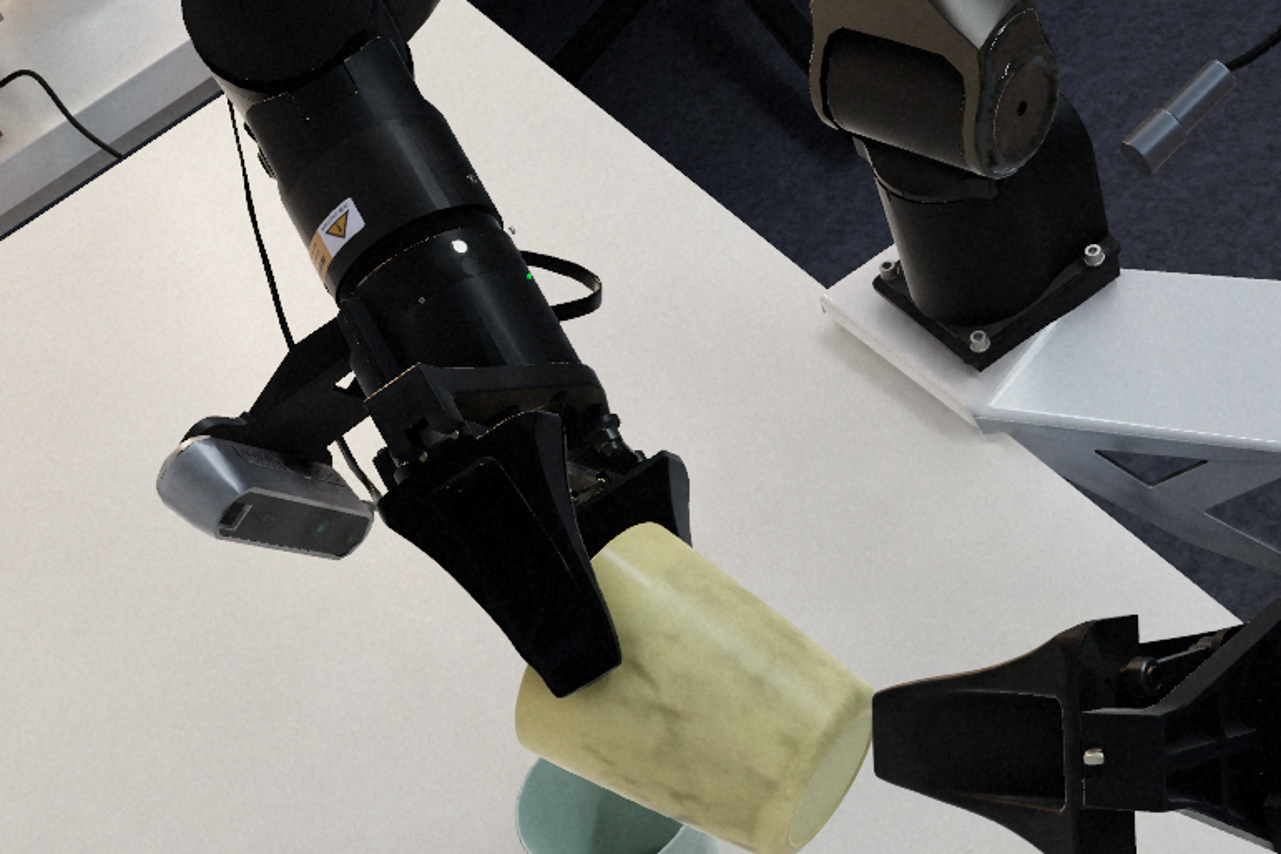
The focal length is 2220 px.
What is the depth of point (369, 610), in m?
1.08
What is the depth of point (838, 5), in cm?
93.9
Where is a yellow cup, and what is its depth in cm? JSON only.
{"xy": [682, 708], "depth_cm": 60.1}
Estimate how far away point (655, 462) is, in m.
0.68
